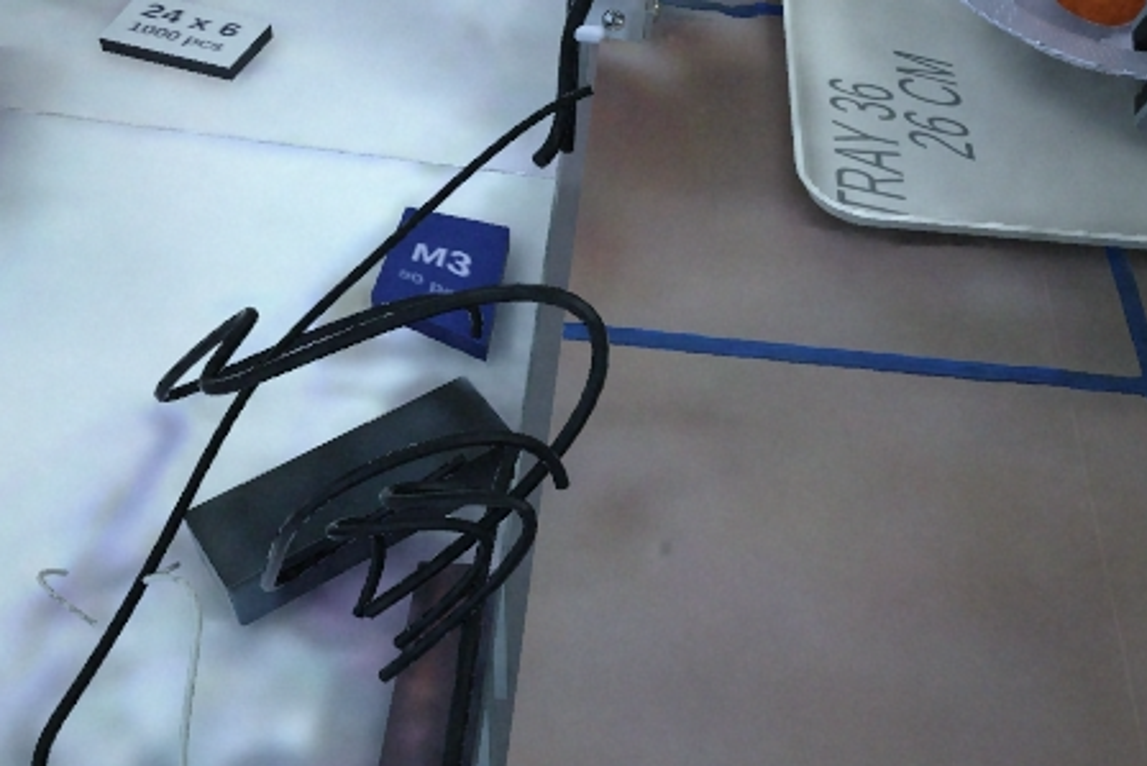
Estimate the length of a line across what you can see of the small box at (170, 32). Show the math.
True size ≈ 8.5 cm
Opposite edges: (115, 19), (258, 53)
Size in pixels = √((258 - 115)² + (53 - 19)²) = 147 px
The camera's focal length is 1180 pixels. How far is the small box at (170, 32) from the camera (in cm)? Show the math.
Distance = focal length · true size / size in pixels = 1180 · 8.5 / 147 = 68.2 cm
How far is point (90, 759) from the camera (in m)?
0.425
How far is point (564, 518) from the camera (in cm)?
41.1
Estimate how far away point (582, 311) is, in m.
0.364
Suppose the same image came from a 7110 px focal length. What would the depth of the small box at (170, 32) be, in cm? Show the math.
Distance = focal length · true size / size in pixels = 7110 · 8.5 / 147 = 411.1 cm
